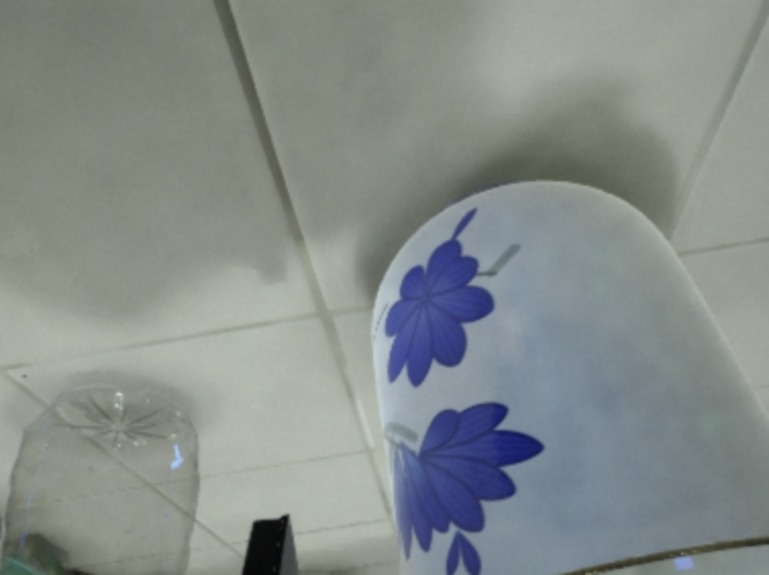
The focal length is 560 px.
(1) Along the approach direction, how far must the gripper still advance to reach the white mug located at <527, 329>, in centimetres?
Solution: 1.9 centimetres
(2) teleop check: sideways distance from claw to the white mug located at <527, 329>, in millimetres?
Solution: right 27 millimetres
